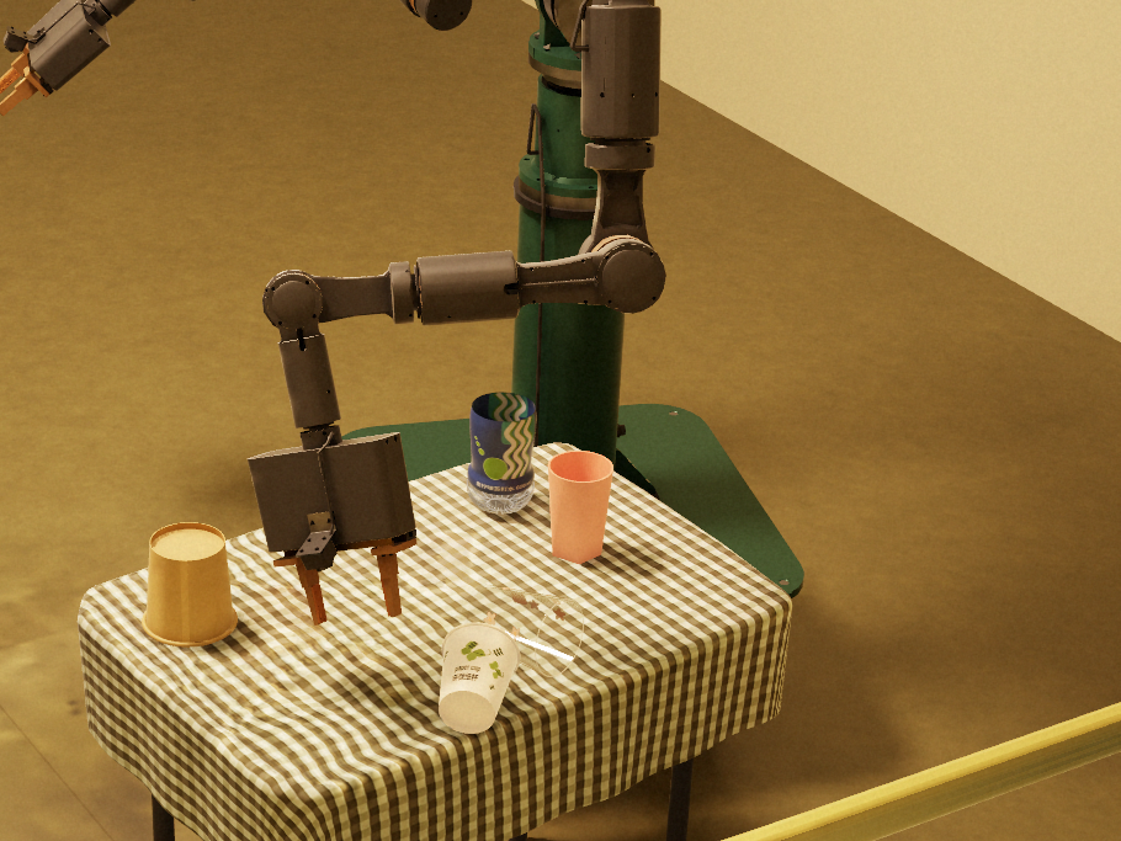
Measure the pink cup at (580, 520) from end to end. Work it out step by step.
Real size ≈ 11.4 cm
Edges: (580, 450), (580, 563)
Apparent size = 563 - 450 = 113 px
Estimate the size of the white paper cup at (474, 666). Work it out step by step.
Real size ≈ 10.1 cm
Edges: (448, 726), (493, 625)
Apparent size = √((493 - 448)² + (726 - 625)²) = 111 px
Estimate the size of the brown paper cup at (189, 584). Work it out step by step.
Real size ≈ 12.1 cm
Edges: (189, 522), (189, 647)
Apparent size = 647 - 522 = 125 px
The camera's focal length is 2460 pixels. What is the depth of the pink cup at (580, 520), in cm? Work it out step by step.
Depth = focal length × real size / apparent size = 2460 × 11.4 / 113 = 248.2 cm
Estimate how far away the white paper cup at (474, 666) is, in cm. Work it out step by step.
Depth = focal length × real size / apparent size = 2460 × 10.1 / 111 = 223.8 cm
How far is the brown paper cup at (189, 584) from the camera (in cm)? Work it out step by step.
Depth = focal length × real size / apparent size = 2460 × 12.1 / 125 = 238.1 cm
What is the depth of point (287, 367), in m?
2.177
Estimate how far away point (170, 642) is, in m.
2.315
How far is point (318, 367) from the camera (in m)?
2.174
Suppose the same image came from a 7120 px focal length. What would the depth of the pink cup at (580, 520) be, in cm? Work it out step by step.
Depth = focal length × real size / apparent size = 7120 × 11.4 / 113 = 718.3 cm
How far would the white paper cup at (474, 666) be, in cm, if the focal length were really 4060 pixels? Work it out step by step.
Depth = focal length × real size / apparent size = 4060 × 10.1 / 111 = 369.4 cm
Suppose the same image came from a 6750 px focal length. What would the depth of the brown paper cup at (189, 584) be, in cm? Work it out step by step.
Depth = focal length × real size / apparent size = 6750 × 12.1 / 125 = 653.4 cm
